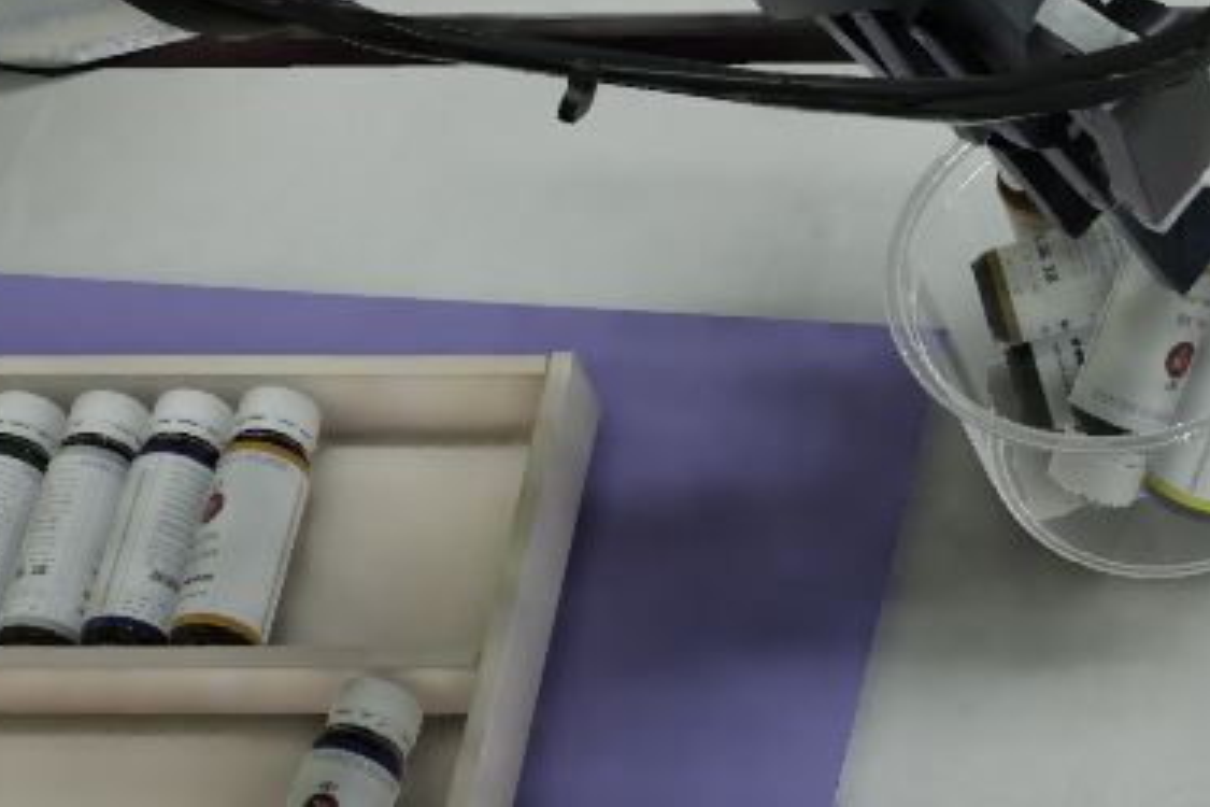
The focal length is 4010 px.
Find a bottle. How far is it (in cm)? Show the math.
Location: (227, 592)
Edges: (196, 531), (290, 558)
Apparent size = √((290 - 196)² + (558 - 531)²) = 98 px
Physical size ≈ 2.5 cm
Depth = focal length · physical size / apparent size = 4010 · 2.5 / 98 = 102.3 cm
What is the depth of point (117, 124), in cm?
115.4
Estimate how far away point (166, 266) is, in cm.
111.6
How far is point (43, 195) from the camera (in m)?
1.143
